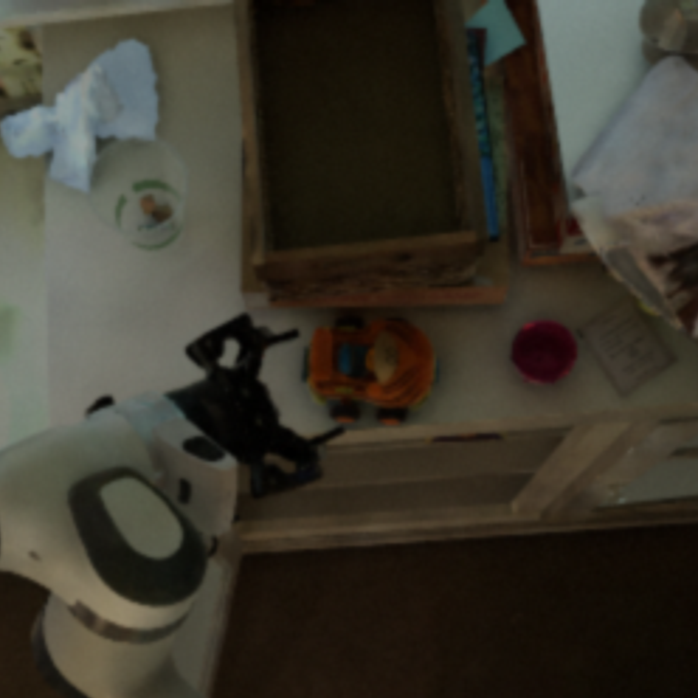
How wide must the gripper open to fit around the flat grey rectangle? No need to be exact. About 0.06 metres
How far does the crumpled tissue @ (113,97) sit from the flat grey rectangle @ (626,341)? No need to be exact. About 0.55 metres
